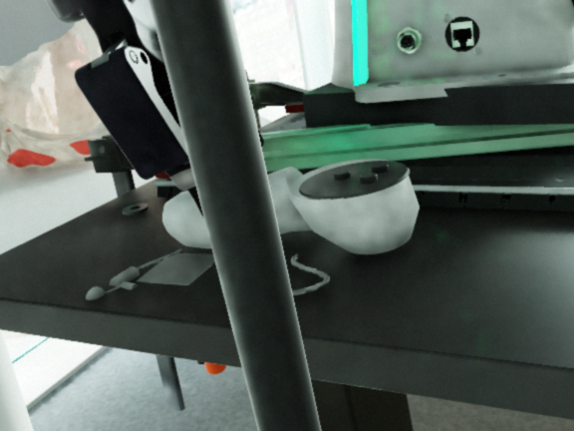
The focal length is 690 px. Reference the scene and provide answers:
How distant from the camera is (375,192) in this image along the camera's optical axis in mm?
344

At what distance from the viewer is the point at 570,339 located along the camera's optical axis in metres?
0.259

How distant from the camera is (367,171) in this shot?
0.376 meters

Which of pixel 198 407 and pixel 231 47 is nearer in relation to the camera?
pixel 231 47

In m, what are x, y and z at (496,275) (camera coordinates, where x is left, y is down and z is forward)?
(-0.098, 0.028, 0.320)

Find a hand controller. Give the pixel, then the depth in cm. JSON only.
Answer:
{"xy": [365, 210], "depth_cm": 34.4}

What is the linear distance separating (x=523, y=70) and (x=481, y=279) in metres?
0.205

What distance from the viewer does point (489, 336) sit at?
0.271 metres

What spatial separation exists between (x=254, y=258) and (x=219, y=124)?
0.127 feet

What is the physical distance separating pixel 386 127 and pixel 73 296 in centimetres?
24.1

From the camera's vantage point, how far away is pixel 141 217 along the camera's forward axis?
49.7cm

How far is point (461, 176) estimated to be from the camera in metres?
0.440

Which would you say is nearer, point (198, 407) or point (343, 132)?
point (343, 132)

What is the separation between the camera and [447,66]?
0.483 metres

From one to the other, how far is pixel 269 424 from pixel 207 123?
0.096 m

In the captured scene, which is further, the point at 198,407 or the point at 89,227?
the point at 198,407

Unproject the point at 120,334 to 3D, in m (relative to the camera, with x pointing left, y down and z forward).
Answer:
(0.084, 0.060, 0.351)

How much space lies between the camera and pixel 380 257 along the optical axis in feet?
1.186
